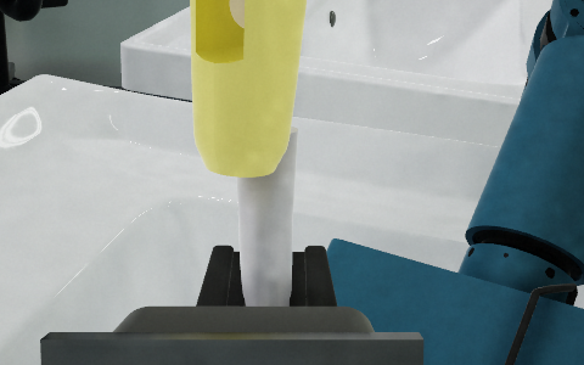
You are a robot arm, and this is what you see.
### Pick the farther one: the yellow bottle brush near (234, 41) or the surface at (56, 167).
surface at (56, 167)

### Pick the farther one: the surface at (414, 225) or the surface at (419, 29).
surface at (419, 29)

### Pick the farther one: the surface at (274, 245) or the surface at (184, 43).
surface at (184, 43)

### Pick the farther one: the surface at (325, 293) or the surface at (113, 79).
surface at (113, 79)

### Calculate the distance from the surface at (325, 293) to the yellow bottle brush near (234, 41). In cm, please. Digits only.
4.8

### How far is the surface at (184, 43) to the surface at (274, 245) in cm? Digits only.
58.1

